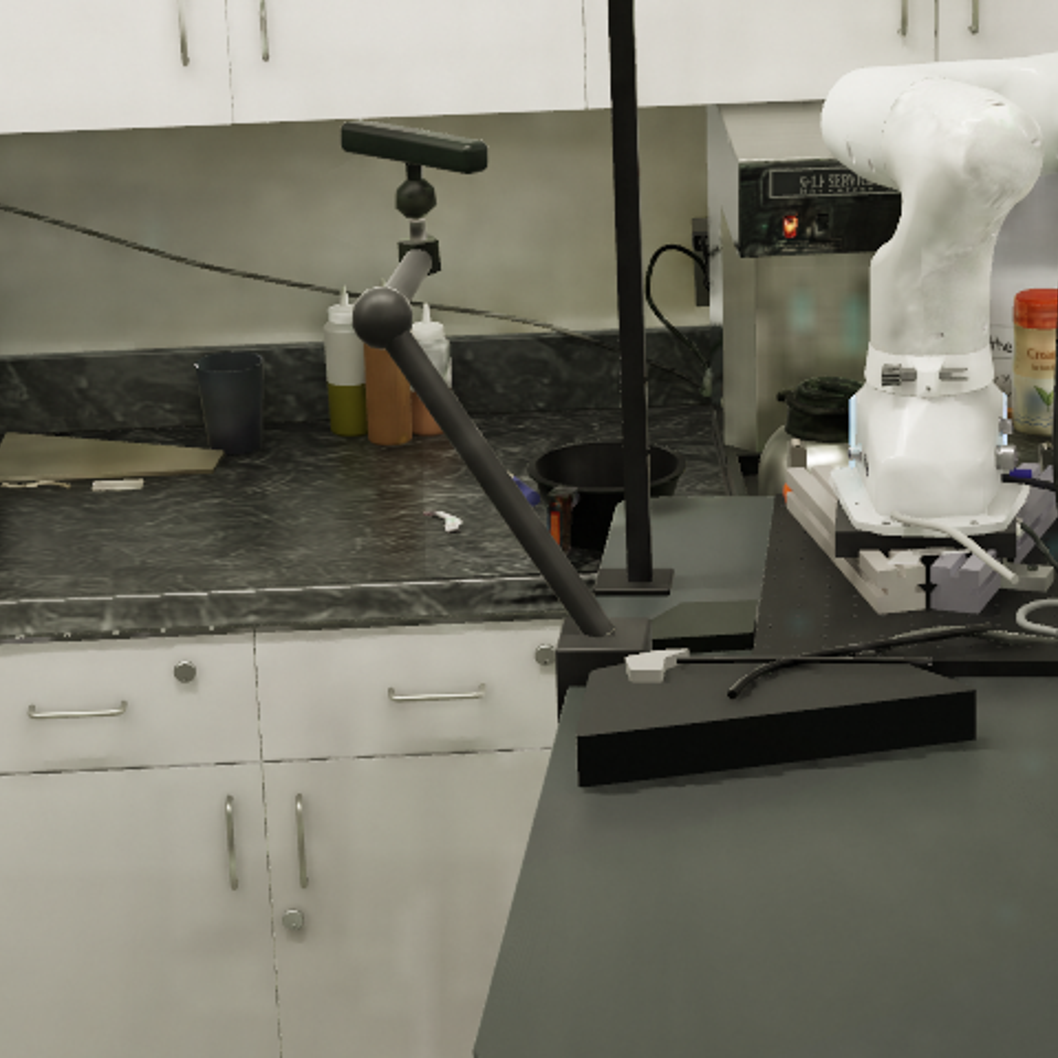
How long would a straight line from the dark tumbler at pixel (234, 373) to the flat tan board at pixel (27, 448) be in m? -> Estimated: 0.29 meters.
How wide is the dark tumbler at pixel (234, 373), for grasping purposes in m? -> I'd put it at 0.07 meters.
Work out how long the dark tumbler at pixel (234, 373) is. Answer in m. -> It's 0.13 meters long.
